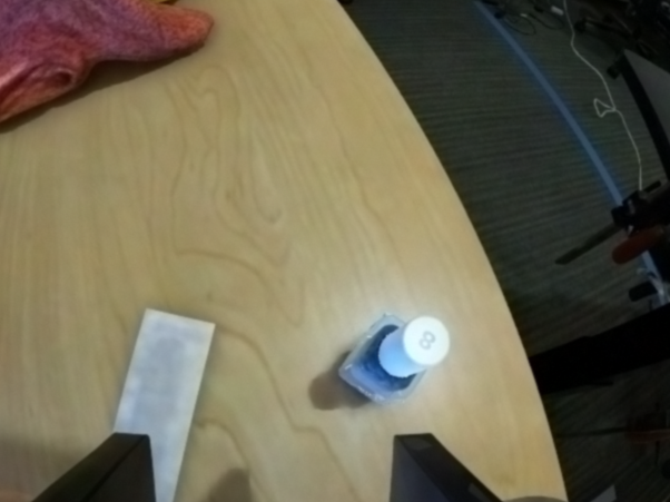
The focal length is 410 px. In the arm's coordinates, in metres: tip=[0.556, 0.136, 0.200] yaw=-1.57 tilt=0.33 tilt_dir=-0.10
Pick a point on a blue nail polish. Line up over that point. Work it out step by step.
Blue nail polish: at (367, 383)
Spot straight below the gripper: (269, 442)
Offset right in the image ≈ 0.040 m
Offset up in the image ≈ 0.025 m
Image right, in the arm's axes = (cos(yaw), sin(yaw)) = (cos(-1.57), sin(-1.57)) = (0.001, -1.000)
Image up, in the arm's axes = (-sin(yaw), cos(yaw)) = (1.000, 0.001)
Move = offset right · image right + offset up · image up = 0.040 · (0.001, -1.000) + 0.025 · (1.000, 0.001) = (0.025, -0.040) m
Goal = tip + move = (0.556, 0.136) + (0.025, -0.040) = (0.581, 0.096) m
Distance to move = √(0.025² + (-0.040)²) = 0.047 m
Lined up before moving (within 0.02 m)? 0.047 ≥ 0.02, so no
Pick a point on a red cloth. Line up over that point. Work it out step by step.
Red cloth: at (30, 22)
Spot straight below the gripper: (269, 442)
Offset right in the image ≈ -0.147 m
Offset up in the image ≈ 0.212 m
Image right, in the arm's axes = (cos(yaw), sin(yaw)) = (cos(-1.57), sin(-1.57)) = (0.001, -1.000)
Image up, in the arm's axes = (-sin(yaw), cos(yaw)) = (1.000, 0.001)
Move = offset right · image right + offset up · image up = -0.147 · (0.001, -1.000) + 0.212 · (1.000, 0.001) = (0.212, 0.147) m
Goal = tip + move = (0.556, 0.136) + (0.212, 0.147) = (0.768, 0.283) m
Distance to move = √(0.212² + 0.147²) = 0.258 m
Lined up before moving (within 0.02 m)? 0.258 ≥ 0.02, so no
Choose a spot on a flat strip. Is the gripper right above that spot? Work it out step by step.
Flat strip: at (149, 411)
Spot straight below the gripper: (269, 442)
Offset right in the image ≈ -0.055 m
Offset up in the image ≈ 0.012 m
Image right, in the arm's axes = (cos(yaw), sin(yaw)) = (cos(-1.57), sin(-1.57)) = (0.001, -1.000)
Image up, in the arm's axes = (-sin(yaw), cos(yaw)) = (1.000, 0.001)
Move = offset right · image right + offset up · image up = -0.055 · (0.001, -1.000) + 0.012 · (1.000, 0.001) = (0.012, 0.055) m
Goal = tip + move = (0.556, 0.136) + (0.012, 0.055) = (0.568, 0.191) m
Distance to move = √(0.012² + 0.055²) = 0.056 m
Lined up (within 0.02 m)? 0.056 ≥ 0.02, so no
